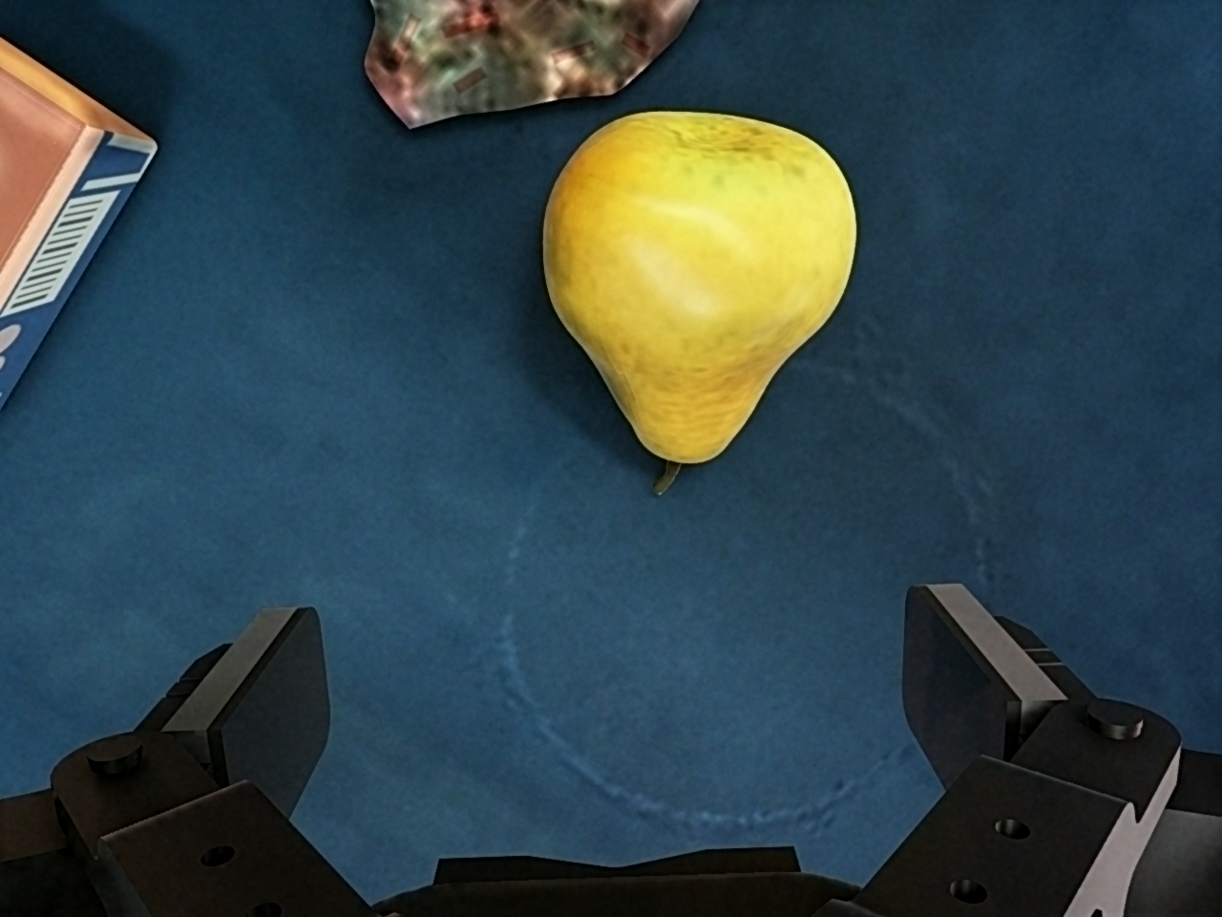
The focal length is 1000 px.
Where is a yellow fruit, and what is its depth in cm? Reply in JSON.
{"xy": [736, 246], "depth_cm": 21.3}
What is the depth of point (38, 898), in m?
0.096
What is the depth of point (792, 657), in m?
0.319
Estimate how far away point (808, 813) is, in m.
0.333
